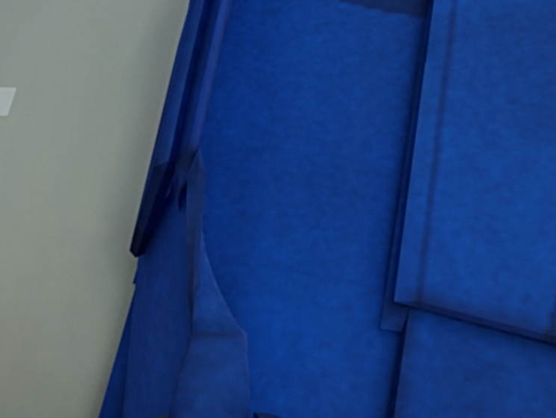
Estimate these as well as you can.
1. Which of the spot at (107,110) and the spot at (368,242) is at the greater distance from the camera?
The spot at (107,110), it's more distant.
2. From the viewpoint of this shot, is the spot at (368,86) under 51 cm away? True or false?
true
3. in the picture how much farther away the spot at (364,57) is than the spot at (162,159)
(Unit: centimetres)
Roughly 8.1 cm farther from the camera.
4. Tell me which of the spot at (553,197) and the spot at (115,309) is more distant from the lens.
The spot at (115,309), it's more distant.
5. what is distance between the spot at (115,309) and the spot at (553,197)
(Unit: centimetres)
That's roughly 13.0 cm.
